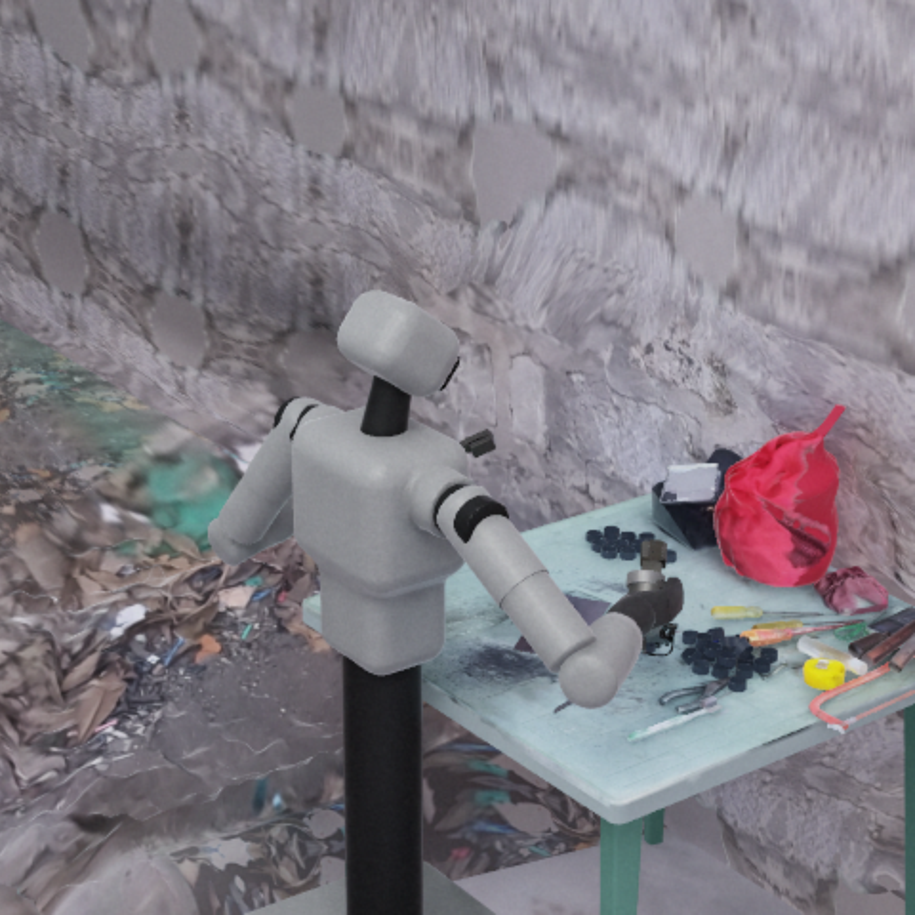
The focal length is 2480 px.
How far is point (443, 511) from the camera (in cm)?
365.9
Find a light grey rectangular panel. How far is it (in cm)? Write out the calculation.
Pixel: (704, 477)
Opposite edges: (663, 484), (714, 484)
Size in pixels = 714 - 663 = 51 px
Actual size ≈ 9.7 cm
Distance = focal length * actual size / size in pixels = 2480 * 9.7 / 51 = 471.7 cm
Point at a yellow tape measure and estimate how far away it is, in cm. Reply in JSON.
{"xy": [818, 673], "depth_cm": 398.2}
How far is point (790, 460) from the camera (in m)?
4.250
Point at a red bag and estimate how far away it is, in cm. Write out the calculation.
Pixel: (792, 508)
Opposite edges: (771, 585), (781, 434)
Size in pixels = sqrt((781 - 771)^2 + (585 - 434)^2) = 151 px
Actual size ≈ 26.8 cm
Distance = focal length * actual size / size in pixels = 2480 * 26.8 / 151 = 440.2 cm
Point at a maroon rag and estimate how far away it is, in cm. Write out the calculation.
Pixel: (839, 597)
Opposite edges: (816, 596), (882, 586)
Size in pixels = sqrt((882 - 816)^2 + (596 - 586)^2) = 67 px
Actual size ≈ 11.4 cm
Distance = focal length * actual size / size in pixels = 2480 * 11.4 / 67 = 422.0 cm
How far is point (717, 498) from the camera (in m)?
4.485
